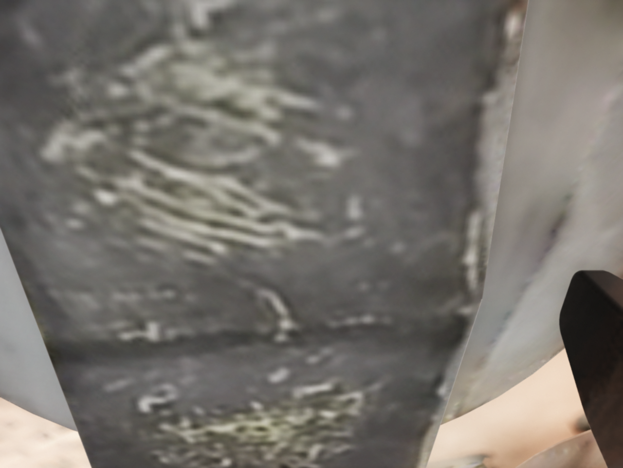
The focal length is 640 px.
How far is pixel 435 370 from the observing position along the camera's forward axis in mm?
109

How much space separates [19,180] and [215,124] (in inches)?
1.07

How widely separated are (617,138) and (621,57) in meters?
0.013

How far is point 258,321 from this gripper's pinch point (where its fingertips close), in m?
0.013

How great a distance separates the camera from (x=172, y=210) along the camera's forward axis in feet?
0.286

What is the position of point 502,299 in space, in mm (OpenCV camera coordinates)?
(34, 12, 114)

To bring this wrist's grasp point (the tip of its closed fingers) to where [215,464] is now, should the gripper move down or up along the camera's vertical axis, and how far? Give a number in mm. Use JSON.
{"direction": "down", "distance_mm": 37}

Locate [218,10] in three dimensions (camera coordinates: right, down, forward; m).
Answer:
(-0.010, -0.025, 0.071)

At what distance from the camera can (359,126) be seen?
3.15 inches

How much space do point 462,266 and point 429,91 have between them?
0.029 metres

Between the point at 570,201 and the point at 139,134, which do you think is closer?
the point at 139,134

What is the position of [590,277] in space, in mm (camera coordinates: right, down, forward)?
(36, 6, 82)

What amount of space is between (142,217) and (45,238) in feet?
0.047

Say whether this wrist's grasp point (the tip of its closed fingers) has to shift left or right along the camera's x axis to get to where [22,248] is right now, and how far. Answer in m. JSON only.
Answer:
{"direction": "left", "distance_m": 0.032}

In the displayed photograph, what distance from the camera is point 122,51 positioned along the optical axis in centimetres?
7.3

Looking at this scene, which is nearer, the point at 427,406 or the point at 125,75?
the point at 125,75

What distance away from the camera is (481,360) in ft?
0.407

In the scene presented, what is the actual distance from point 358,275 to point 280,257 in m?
0.012

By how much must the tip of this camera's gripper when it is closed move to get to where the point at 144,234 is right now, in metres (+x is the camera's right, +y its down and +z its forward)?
(-0.015, -0.007, 0.001)

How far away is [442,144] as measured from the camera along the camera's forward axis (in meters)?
0.082

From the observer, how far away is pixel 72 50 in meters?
0.073

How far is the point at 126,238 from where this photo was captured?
9.0cm

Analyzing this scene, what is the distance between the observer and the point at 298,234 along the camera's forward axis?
9.0 centimetres

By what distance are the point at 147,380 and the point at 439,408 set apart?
0.168 ft
